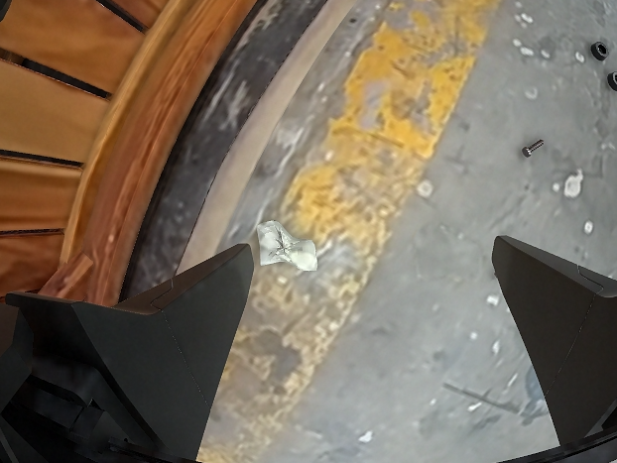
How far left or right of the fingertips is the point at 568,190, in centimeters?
14.3cm right.

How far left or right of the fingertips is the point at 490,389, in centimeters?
9.5cm right.

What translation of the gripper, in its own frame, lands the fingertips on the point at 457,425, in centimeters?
7.6cm right, 16.0cm down, 2.3cm forward.

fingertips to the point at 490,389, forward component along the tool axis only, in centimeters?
3.4cm.

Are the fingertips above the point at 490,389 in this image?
Yes.

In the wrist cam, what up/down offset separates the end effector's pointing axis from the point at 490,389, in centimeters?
13.0cm down.

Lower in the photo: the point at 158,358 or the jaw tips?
The point at 158,358.

